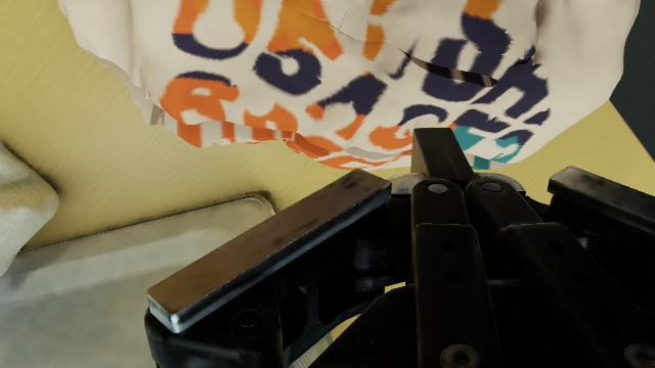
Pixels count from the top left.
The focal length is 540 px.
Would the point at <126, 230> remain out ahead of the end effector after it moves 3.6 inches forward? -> yes
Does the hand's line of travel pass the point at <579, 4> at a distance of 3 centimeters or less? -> no
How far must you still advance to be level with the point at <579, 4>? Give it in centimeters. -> 4.0
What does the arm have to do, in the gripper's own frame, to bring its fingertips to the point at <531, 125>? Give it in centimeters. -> right: 5.8, then down: 1.8, then forward: 7.0
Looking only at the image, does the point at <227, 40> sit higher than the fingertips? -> yes
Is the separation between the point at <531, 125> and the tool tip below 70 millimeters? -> no
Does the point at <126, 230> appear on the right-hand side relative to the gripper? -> no
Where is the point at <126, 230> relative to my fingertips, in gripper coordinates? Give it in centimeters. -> left: 17.8, then down: 13.8, then forward: 16.6
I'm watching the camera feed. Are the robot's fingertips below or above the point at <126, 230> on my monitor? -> above
